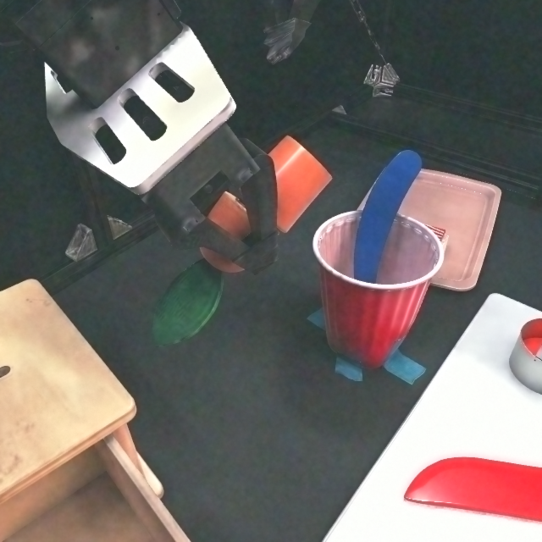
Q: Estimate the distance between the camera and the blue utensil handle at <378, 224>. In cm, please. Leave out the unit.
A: 42.1
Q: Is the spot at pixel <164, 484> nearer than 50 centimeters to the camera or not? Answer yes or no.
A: Yes
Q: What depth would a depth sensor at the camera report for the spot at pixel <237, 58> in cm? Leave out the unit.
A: 63.2
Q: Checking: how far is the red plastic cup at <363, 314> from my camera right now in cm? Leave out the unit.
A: 39.0
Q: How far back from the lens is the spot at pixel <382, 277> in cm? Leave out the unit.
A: 46.4
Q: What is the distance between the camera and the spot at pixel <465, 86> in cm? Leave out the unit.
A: 86.5
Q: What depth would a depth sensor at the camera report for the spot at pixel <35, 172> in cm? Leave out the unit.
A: 48.0
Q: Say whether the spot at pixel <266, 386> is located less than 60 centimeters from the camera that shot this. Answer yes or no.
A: Yes
